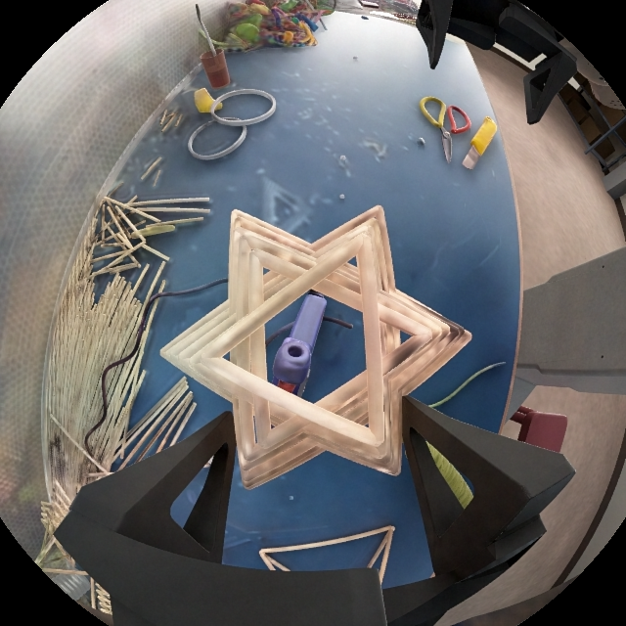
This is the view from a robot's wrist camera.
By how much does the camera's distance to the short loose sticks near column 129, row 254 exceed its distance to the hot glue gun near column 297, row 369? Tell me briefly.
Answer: Around 10.6 cm deeper.
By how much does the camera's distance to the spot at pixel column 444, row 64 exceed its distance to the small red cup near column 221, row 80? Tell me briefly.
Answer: Around 5.6 cm deeper.
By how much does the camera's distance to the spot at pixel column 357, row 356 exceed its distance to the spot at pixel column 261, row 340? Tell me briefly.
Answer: Around 16.6 cm deeper.
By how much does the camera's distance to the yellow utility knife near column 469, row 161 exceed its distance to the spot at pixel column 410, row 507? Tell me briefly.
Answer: Around 5.8 cm deeper.
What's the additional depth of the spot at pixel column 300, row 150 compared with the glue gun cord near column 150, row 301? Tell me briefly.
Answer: Something like 4.3 cm.
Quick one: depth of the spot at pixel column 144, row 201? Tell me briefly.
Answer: Somewhere near 26.4 cm.
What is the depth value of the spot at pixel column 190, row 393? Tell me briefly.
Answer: About 22.7 cm.
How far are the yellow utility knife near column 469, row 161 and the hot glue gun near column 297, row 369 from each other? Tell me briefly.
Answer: 36.0 cm or so.
